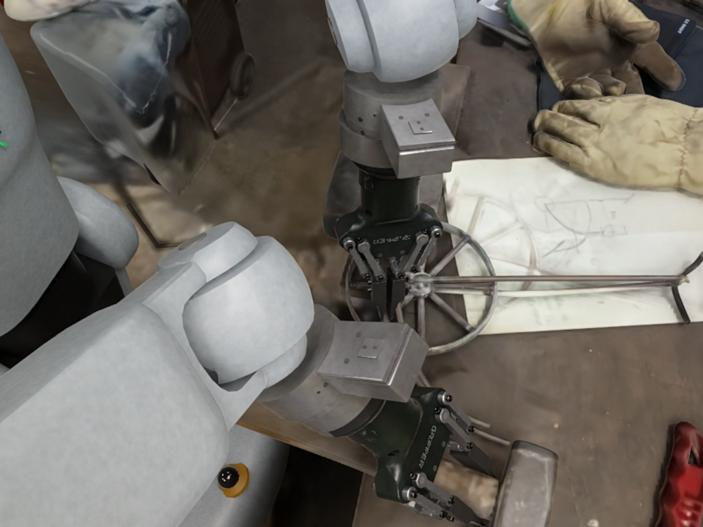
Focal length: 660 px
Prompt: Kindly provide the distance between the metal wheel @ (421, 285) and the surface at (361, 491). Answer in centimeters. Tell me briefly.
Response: My estimate is 21.6 cm.

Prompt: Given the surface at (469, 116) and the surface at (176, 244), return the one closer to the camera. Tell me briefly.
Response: the surface at (469, 116)

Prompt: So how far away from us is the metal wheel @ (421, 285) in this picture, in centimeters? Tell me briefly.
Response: It's 69.9 cm away.

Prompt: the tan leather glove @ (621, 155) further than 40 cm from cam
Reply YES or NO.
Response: YES.

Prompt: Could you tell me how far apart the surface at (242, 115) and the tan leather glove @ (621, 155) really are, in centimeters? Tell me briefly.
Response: 154.5 cm or so.

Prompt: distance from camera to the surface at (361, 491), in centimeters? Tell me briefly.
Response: The depth is 61.1 cm.

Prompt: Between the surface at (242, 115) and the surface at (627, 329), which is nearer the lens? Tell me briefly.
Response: The surface at (627, 329), by the look of it.

